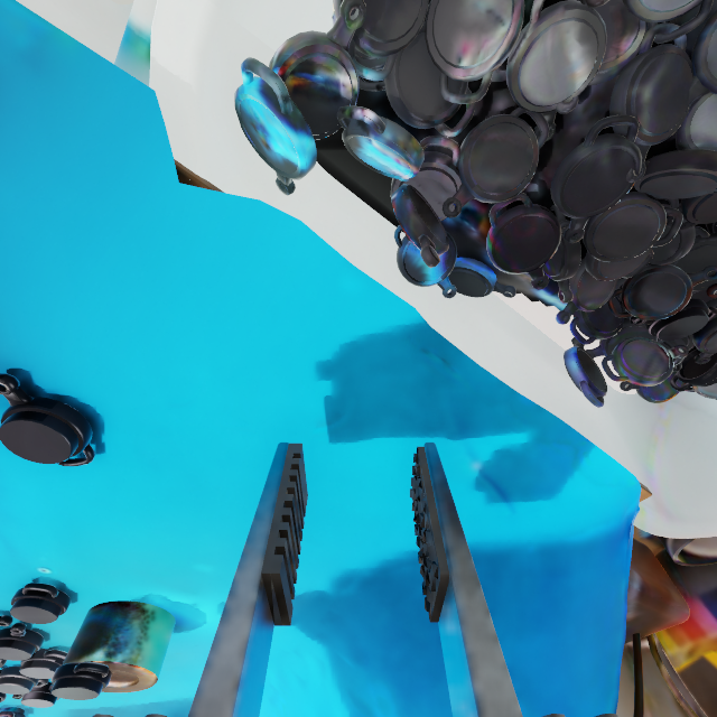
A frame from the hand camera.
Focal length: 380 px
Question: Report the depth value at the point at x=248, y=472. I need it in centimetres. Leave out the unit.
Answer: 14.7

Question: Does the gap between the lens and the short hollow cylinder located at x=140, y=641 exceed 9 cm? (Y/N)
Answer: Y

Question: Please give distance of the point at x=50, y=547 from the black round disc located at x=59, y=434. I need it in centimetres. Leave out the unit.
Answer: 9.3

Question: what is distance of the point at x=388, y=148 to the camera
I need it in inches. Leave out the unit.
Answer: 4.3

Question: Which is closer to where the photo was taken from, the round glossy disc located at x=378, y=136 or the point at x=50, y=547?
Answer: round glossy disc located at x=378, y=136

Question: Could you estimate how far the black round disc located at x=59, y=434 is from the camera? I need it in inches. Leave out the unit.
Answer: 4.7

